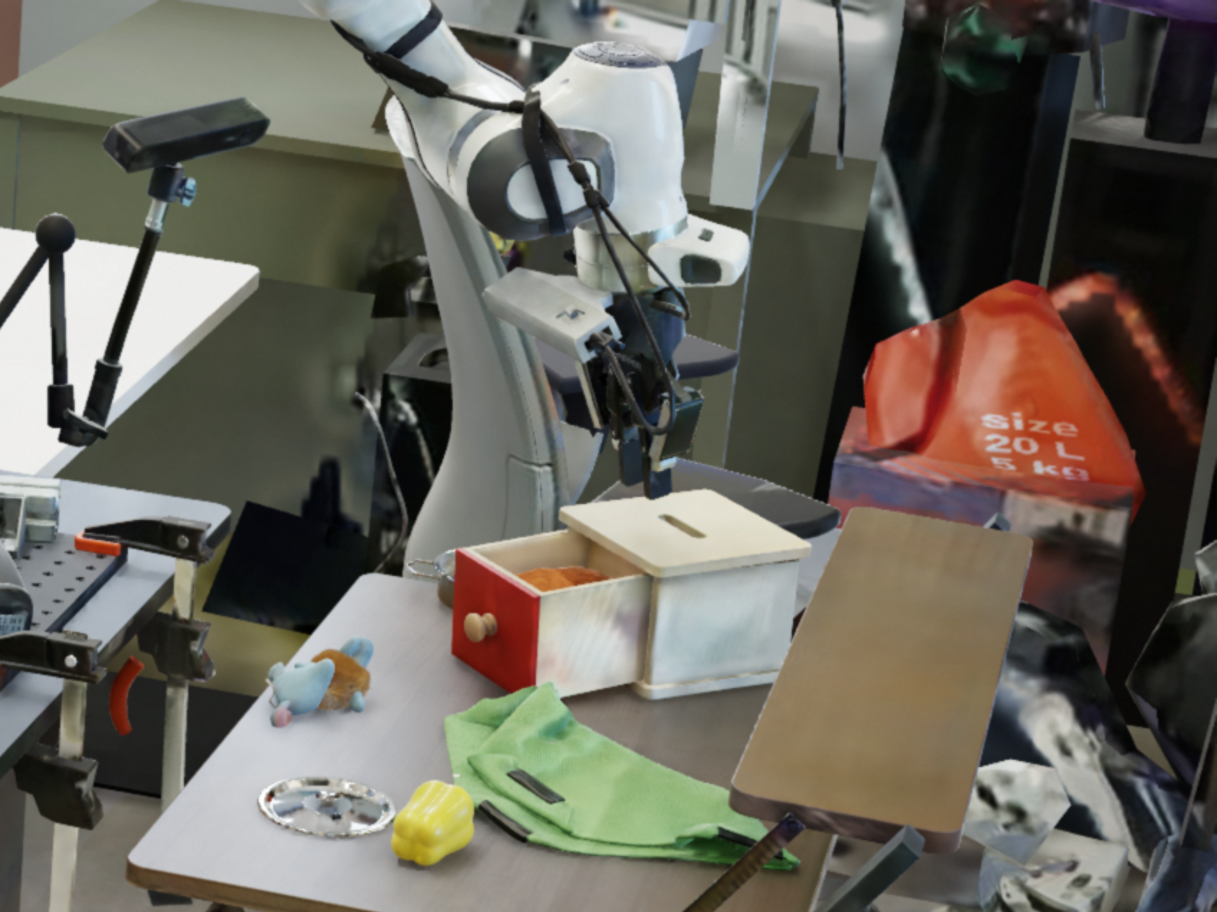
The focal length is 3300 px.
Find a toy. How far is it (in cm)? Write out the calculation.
Location: (296, 694)
Edges: (273, 691), (370, 671)
Span in pixels = sqrt((370 - 273)^2 + (691 - 671)^2) = 99 px
Real span: about 7.8 cm
Depth = focal length * real span / span in pixels = 3300 * 7.8 / 99 = 260.0 cm
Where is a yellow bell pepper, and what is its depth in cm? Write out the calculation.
Location: (451, 829)
Edges: (423, 864), (445, 784)
Span in pixels = sqrt((445 - 423)^2 + (864 - 784)^2) = 83 px
Real span: about 6.0 cm
Depth = focal length * real span / span in pixels = 3300 * 6.0 / 83 = 238.6 cm
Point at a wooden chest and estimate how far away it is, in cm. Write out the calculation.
Location: (713, 559)
Edges: (454, 594), (796, 594)
Span in pixels = 796 - 454 = 342 px
Real span: about 27.2 cm
Depth = focal length * real span / span in pixels = 3300 * 27.2 / 342 = 262.5 cm
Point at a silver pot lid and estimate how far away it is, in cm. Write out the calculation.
Location: (321, 794)
Edges: (258, 807), (396, 807)
Span in pixels = 396 - 258 = 138 px
Real span: about 9.8 cm
Depth = focal length * real span / span in pixels = 3300 * 9.8 / 138 = 234.3 cm
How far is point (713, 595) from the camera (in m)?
2.577
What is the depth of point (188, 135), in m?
2.657
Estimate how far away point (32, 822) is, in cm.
387.0
